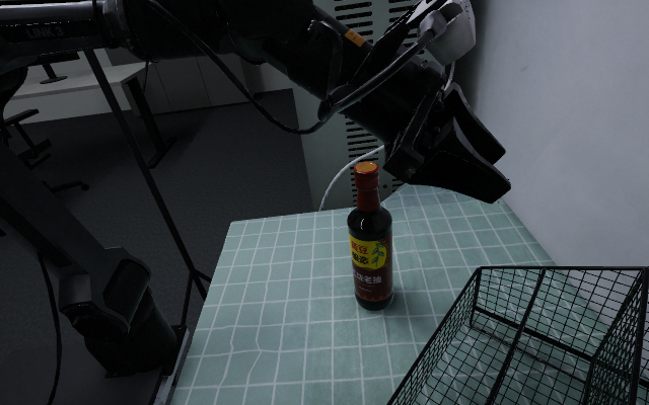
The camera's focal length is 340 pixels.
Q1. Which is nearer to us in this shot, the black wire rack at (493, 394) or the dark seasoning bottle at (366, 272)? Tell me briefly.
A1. It looks like the black wire rack is nearer.

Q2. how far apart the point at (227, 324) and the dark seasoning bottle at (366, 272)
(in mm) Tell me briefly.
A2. They're about 247 millimetres apart.

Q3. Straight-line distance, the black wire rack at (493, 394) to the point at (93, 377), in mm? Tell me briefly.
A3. It's about 509 millimetres.

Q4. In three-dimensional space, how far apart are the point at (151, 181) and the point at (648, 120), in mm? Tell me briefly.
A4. Roughly 1103 millimetres.

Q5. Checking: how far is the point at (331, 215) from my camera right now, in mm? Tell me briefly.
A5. About 773 millimetres.

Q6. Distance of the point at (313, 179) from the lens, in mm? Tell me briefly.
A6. Depth: 881 millimetres.

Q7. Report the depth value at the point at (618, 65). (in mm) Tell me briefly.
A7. Roughly 409 millimetres from the viewpoint.

